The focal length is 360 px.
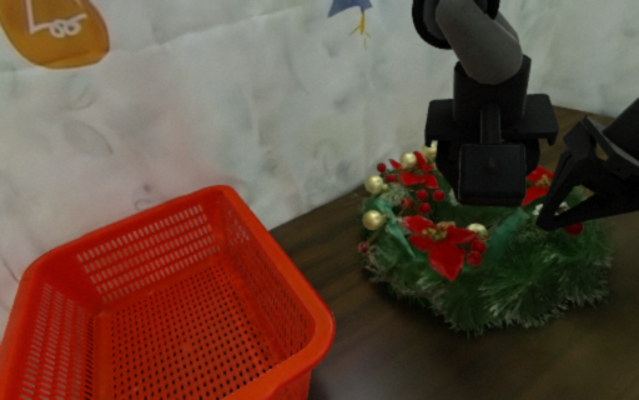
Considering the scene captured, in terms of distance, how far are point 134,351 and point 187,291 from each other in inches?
3.52

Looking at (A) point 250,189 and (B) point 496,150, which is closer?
(B) point 496,150

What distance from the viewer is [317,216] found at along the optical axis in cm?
58.6

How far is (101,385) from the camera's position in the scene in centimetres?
37.6

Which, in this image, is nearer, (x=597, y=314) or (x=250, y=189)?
(x=597, y=314)

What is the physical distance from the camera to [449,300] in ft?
1.225

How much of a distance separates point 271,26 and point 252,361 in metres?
0.400

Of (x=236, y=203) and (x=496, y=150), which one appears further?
(x=236, y=203)

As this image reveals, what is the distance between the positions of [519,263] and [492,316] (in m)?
0.061

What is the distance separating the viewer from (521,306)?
0.364 meters

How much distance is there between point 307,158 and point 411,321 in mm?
304

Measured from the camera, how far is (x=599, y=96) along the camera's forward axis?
0.730m

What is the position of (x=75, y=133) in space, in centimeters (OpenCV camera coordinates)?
(-28.3, -7.7, 41.6)

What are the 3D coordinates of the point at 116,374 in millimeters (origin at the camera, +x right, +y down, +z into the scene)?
(-218, 187, 386)

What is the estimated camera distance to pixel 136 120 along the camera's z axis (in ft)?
1.443

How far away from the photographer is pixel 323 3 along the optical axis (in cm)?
51.4

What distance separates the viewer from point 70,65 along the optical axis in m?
0.389
